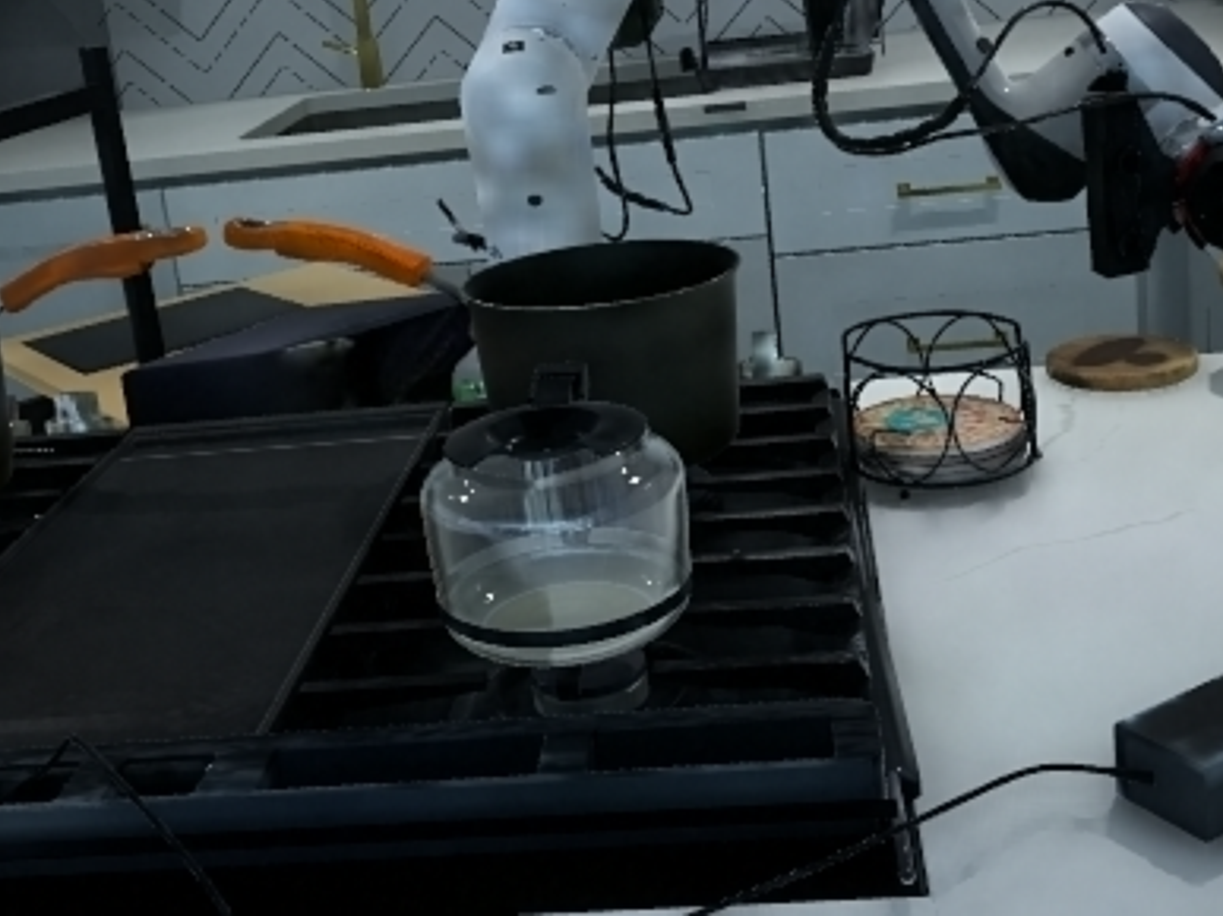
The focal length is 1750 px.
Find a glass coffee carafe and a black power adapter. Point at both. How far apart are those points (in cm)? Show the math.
Glass coffee carafe: at (564, 570), depth ≈ 76.1 cm
Black power adapter: at (1218, 724), depth ≈ 67.8 cm
Difference in the image plane ≈ 25.9 cm
Depth difference = 76.1 − 67.8 = 8.3 cm
Straight-line distance = √(difference in the image plane² + depth difference²) = √(25.9² + 8.3²) = 27.2 cm
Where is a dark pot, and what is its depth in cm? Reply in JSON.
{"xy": [668, 361], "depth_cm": 98.7}
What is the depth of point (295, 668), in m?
0.826
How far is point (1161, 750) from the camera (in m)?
0.668
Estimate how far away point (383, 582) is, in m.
0.913
